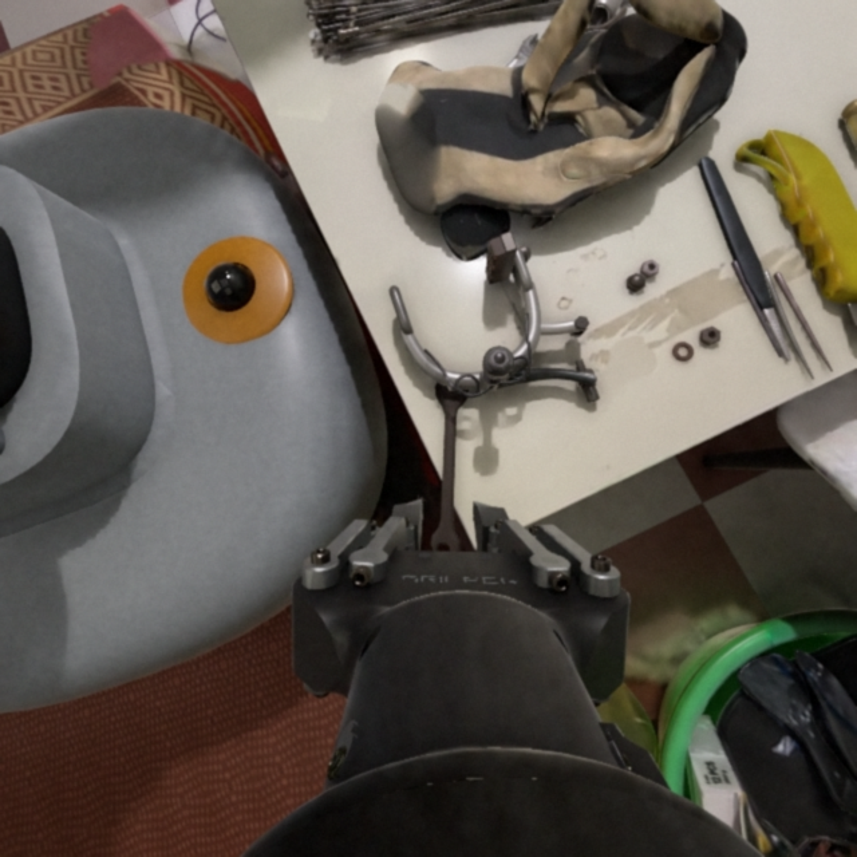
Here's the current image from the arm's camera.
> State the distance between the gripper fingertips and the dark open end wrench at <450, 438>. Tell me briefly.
roughly 5 cm
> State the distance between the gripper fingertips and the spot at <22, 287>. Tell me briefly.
roughly 31 cm
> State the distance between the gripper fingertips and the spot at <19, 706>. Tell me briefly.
roughly 41 cm
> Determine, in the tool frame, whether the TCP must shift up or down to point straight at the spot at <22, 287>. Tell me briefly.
Go up.
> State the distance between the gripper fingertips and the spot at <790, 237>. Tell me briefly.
roughly 28 cm
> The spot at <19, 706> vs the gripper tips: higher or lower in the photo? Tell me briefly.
In the photo, the spot at <19, 706> appears lower than the gripper tips.
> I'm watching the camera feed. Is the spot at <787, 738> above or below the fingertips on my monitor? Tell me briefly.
The spot at <787, 738> appears below the fingertips in the photo.
